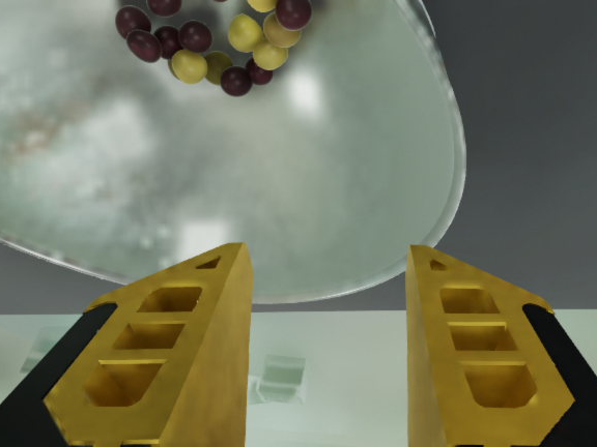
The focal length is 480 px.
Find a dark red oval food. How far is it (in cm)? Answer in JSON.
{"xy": [124, 21], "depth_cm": 20.0}
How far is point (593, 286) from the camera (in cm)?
37.7
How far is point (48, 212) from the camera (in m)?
0.225
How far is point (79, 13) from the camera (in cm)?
20.3
